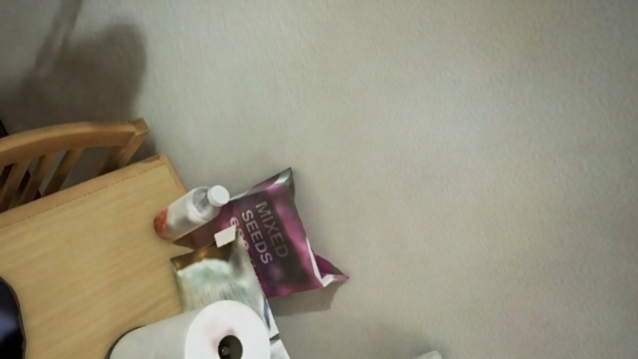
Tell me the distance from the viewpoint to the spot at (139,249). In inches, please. 40.7
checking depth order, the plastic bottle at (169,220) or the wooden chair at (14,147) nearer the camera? wooden chair
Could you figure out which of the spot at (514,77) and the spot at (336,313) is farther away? spot at (336,313)
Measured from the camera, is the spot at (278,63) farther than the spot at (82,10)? no
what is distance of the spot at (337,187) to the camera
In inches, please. 35.5
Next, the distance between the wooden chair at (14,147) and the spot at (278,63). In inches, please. 17.3
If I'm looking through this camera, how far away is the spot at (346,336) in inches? 39.7
